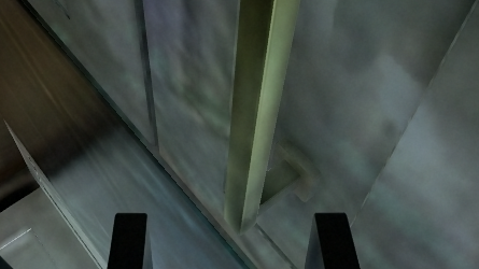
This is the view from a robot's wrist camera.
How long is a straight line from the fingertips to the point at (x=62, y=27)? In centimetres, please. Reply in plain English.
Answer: roughly 26.9 cm
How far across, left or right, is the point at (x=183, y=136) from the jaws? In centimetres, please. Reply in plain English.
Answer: It's 1.6 cm to the left.
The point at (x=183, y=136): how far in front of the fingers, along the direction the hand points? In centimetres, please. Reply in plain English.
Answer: 13.7 cm more.
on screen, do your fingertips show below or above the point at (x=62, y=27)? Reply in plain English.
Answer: In the frame, the fingertips are below the point at (x=62, y=27).
